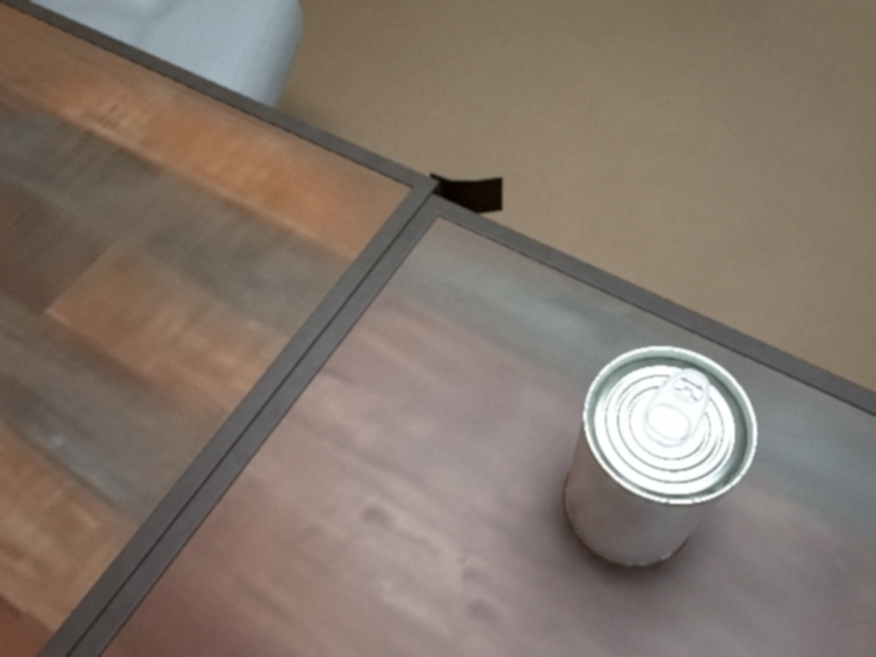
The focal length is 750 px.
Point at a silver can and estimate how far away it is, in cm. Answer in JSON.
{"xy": [650, 438], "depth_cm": 23.6}
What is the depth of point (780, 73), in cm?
144.2
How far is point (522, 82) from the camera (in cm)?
147.8
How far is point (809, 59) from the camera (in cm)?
145.4
